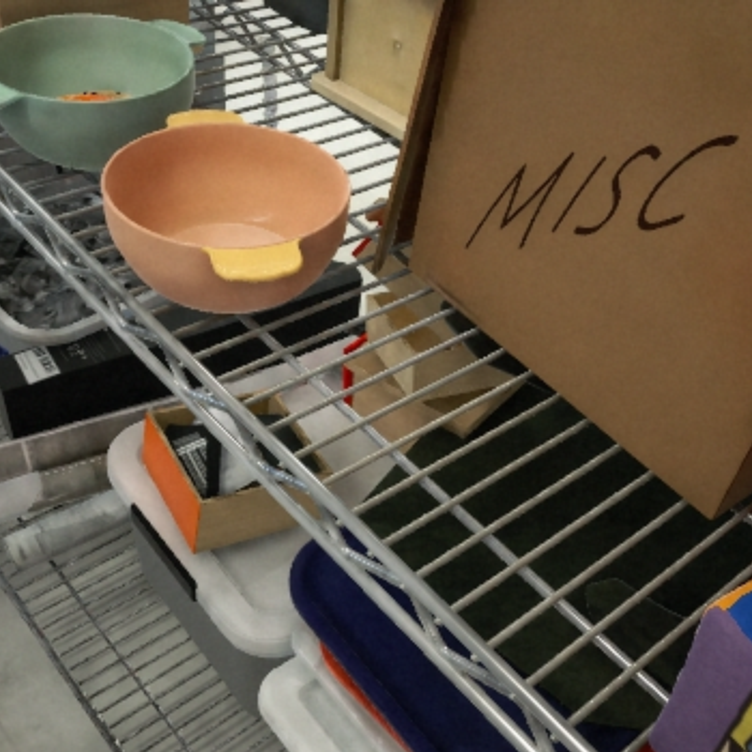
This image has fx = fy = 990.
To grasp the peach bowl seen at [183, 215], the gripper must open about 12.0 cm.
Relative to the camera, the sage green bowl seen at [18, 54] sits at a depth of 59.0 cm.
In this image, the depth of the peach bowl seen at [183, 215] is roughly 53.0 cm.
